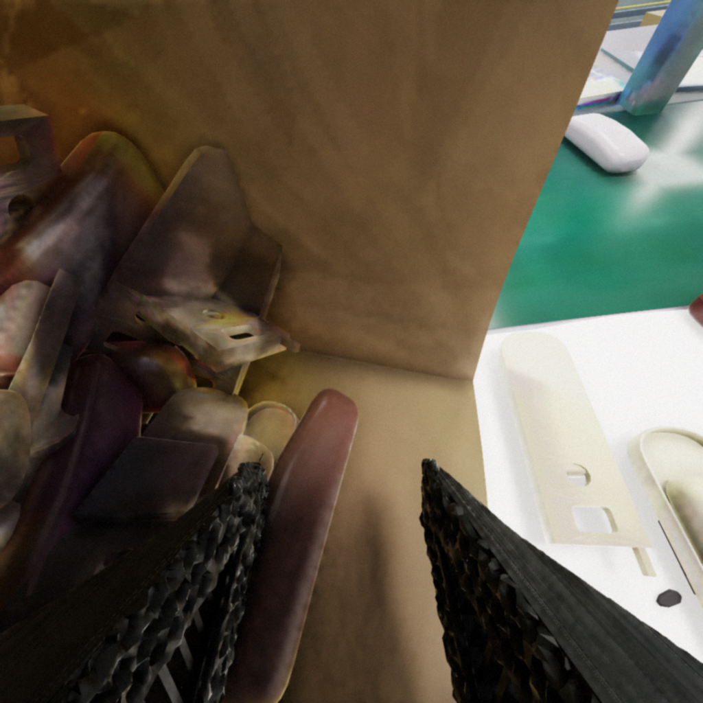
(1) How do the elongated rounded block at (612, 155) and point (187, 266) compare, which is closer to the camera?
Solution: Point (187, 266).
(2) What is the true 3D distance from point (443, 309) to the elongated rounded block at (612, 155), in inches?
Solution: 11.5in.
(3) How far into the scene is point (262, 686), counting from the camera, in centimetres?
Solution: 7.9cm.
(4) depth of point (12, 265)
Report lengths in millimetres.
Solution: 98mm.
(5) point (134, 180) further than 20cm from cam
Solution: No.
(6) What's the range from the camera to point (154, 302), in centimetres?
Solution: 12.0cm.
